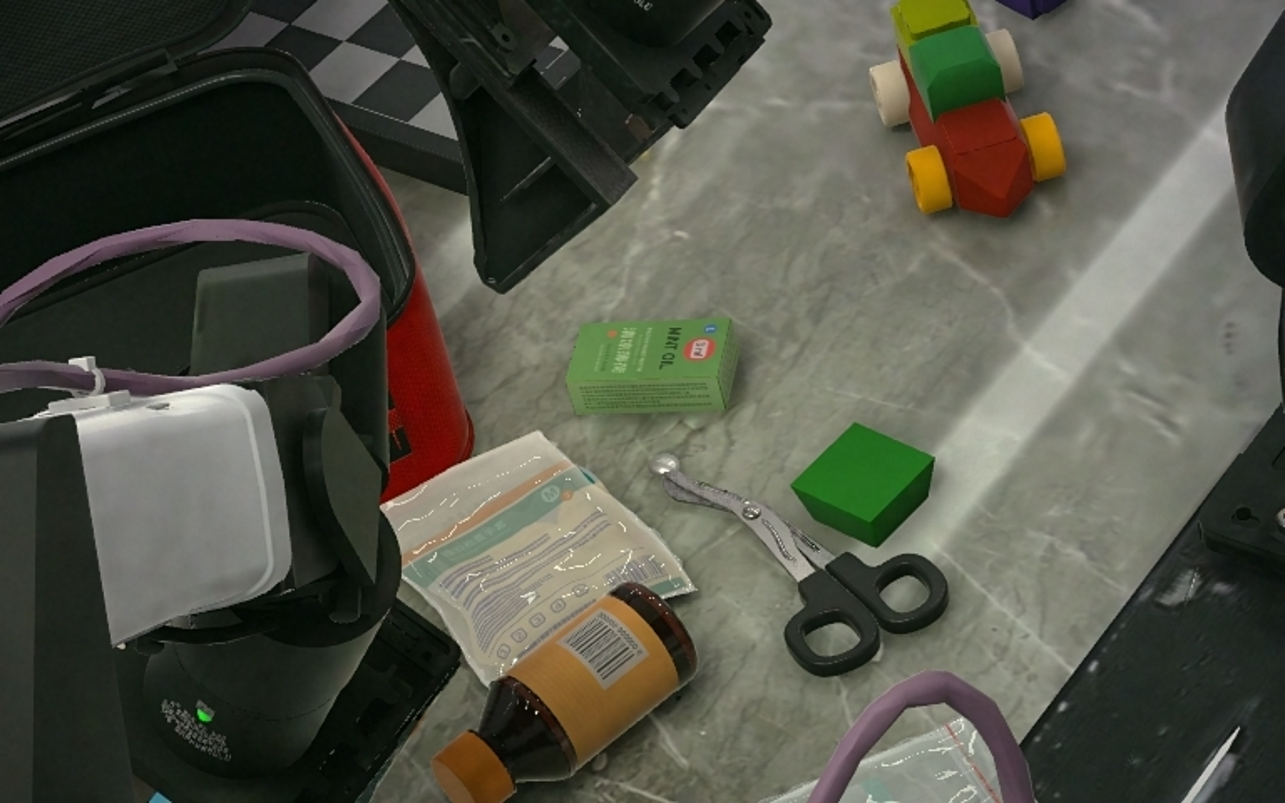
Input: Give me a length estimate for the green small box located at (x=670, y=355). (in cm)
Output: 7 centimetres.
Input: Wider than 10 centimetres? I mean the green block located at (x=867, y=506).
Output: No.
Input: width of the brown medicine bottle located at (x=583, y=708)? (in cm)
Output: 4 centimetres.
Input: The black handled scissors is how far from the camera? (in cm)
Output: 121 centimetres.
Input: how far away is the green block located at (x=867, y=506) from the camera in this shot
(in cm)
Output: 122 centimetres.
Input: I need the length of the brown medicine bottle located at (x=583, y=708). (in cm)
Output: 8 centimetres.
Input: Compute the norm of the vector from the black handled scissors located at (x=840, y=593) to the green block located at (x=867, y=506). (in cm)
Output: 4 centimetres.
